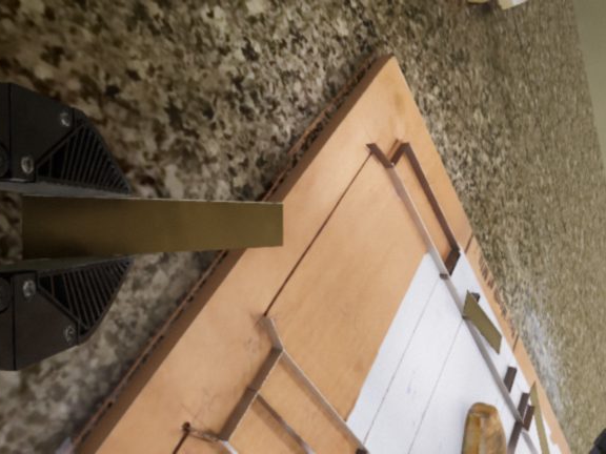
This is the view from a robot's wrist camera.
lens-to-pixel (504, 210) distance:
64 centimetres
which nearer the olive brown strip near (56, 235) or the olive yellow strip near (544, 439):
The olive brown strip
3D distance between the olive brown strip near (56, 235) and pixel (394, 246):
30 centimetres
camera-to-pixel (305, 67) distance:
37 centimetres
